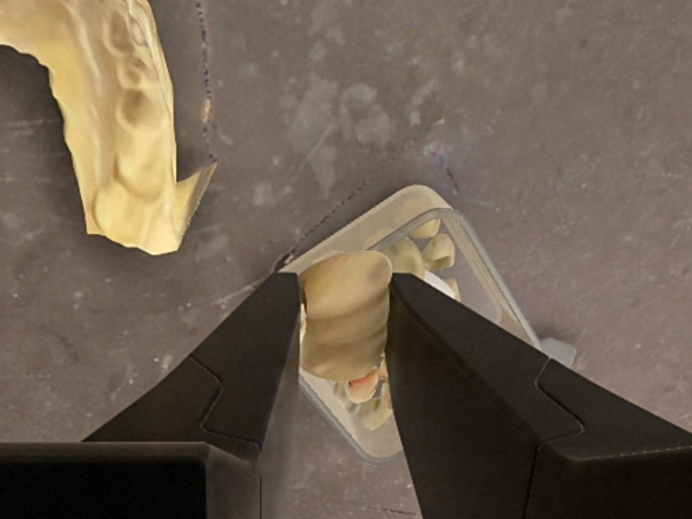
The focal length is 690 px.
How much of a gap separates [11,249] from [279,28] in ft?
0.24

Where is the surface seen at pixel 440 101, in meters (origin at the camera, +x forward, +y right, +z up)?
(0.148, 0.020, 0.035)

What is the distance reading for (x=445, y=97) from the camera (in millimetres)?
148

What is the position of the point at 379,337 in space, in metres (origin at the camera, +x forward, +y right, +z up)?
(0.107, 0.005, -0.011)

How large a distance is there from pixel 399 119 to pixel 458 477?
0.285 feet

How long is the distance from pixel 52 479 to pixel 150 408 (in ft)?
0.10

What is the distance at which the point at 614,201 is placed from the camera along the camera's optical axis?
0.557 ft

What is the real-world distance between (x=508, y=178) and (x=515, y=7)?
0.04 meters

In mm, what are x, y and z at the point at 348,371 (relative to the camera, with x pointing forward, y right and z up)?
(106, 0, -16)

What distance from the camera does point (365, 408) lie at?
168mm

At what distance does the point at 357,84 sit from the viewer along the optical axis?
14.2 centimetres

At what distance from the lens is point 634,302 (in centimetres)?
18.5

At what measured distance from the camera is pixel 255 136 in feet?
0.47

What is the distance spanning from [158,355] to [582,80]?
114 millimetres

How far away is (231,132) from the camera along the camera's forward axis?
0.462 feet

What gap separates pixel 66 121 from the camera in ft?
0.39

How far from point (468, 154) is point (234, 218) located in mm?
54

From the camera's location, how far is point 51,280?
0.482 ft
